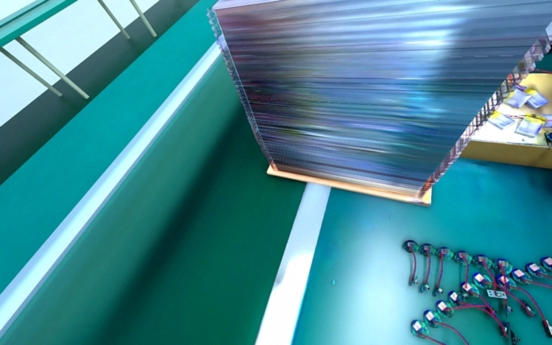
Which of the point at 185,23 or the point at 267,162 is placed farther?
the point at 185,23

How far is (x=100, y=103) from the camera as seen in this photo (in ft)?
2.246

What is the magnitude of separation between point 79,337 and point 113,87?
0.733m

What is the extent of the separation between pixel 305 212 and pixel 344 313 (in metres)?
0.135

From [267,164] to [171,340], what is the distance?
0.298 m

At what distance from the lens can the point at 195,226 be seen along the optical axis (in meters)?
0.367

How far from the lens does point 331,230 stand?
30.3 cm

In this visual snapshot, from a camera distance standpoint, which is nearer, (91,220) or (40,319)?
(40,319)

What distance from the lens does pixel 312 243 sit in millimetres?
298

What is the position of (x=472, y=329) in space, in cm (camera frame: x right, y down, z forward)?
(20.4, 16.3, 21.8)

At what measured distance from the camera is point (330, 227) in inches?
12.03

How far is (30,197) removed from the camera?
0.506 meters

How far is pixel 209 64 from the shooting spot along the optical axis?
0.653 meters

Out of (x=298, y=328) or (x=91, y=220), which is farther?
(x=91, y=220)

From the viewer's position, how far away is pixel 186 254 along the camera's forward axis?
0.344 meters

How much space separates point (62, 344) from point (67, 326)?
22 mm

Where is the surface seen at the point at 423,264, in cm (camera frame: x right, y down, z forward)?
(18.1, 11.2, 25.6)
